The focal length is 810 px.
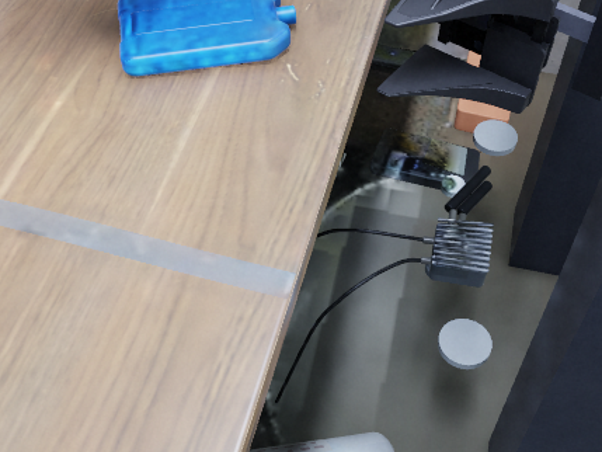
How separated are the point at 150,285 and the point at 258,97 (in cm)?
18.3

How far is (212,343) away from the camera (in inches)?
19.41

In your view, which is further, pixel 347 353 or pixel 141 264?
pixel 347 353

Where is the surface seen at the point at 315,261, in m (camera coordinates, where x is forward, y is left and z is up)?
(1.586, -0.027, -0.069)

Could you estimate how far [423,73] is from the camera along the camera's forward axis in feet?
2.20

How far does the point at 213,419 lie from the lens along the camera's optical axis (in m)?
0.46

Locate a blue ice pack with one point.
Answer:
(155, 40)

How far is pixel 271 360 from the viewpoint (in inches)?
19.27

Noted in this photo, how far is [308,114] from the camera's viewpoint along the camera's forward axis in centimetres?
61.1

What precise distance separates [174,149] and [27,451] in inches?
9.24

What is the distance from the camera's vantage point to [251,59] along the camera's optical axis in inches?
25.21

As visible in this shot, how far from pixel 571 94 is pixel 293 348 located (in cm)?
64.2

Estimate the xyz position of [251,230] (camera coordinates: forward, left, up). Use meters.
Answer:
(0.544, 0.033, -0.003)

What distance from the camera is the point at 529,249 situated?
1.52m

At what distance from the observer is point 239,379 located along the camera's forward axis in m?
0.48

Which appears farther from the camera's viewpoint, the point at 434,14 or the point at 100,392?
the point at 434,14

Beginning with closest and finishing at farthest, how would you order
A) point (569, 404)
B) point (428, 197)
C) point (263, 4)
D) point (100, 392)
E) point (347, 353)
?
point (100, 392)
point (263, 4)
point (569, 404)
point (347, 353)
point (428, 197)

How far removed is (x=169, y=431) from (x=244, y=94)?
27.4 centimetres
